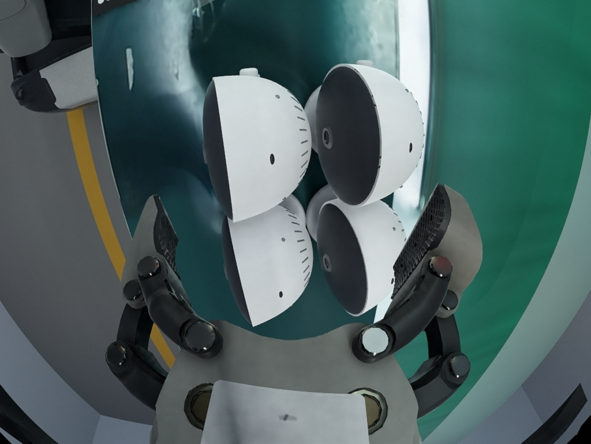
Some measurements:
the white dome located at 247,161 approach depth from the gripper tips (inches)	1.2
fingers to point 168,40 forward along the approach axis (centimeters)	19.4
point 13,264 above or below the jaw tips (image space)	below
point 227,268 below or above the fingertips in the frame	below
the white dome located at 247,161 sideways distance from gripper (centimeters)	left by 2.8
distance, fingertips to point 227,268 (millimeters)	120
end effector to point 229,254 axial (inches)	0.6
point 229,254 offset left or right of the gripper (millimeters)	left by 51
